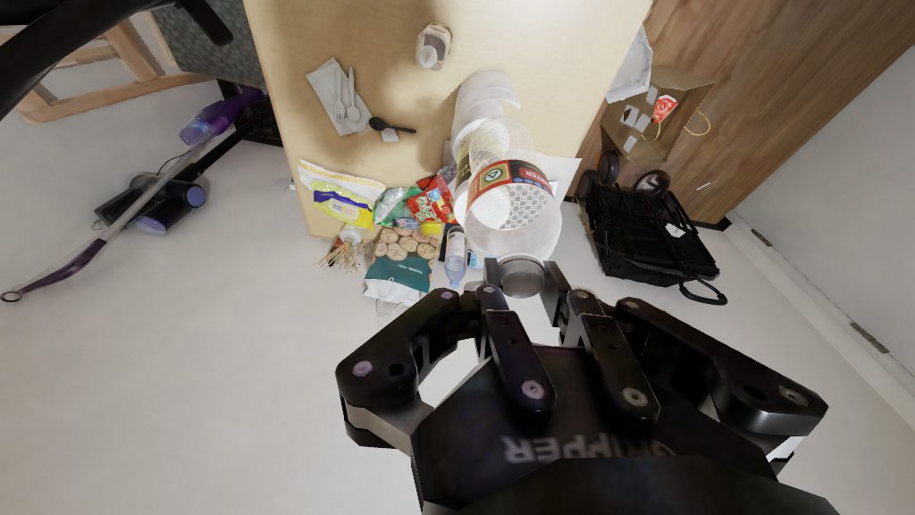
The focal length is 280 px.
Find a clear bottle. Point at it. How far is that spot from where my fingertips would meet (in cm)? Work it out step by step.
Where the fingertips would meet: at (518, 273), depth ≈ 16.8 cm
Clear bottle: at (496, 208), depth ≈ 16.9 cm
Ahead = object depth - fingertip depth = 16.9 - 16.8 = 0.1 cm
Right of the fingertips ≈ -1.3 cm
Down from the fingertips ≈ -4.0 cm
Distance = √(ahead² + right² + down²) = √(0.1² + (-1.3)² + (-4.0)²) = 4.2 cm
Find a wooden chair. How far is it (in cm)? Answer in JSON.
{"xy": [130, 52], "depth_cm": 91.8}
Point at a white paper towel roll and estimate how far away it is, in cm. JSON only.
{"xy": [491, 88], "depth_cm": 54.4}
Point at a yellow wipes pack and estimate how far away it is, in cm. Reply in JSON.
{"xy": [347, 211], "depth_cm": 98.0}
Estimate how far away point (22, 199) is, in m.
0.80
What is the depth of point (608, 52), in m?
0.65
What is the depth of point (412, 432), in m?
0.07
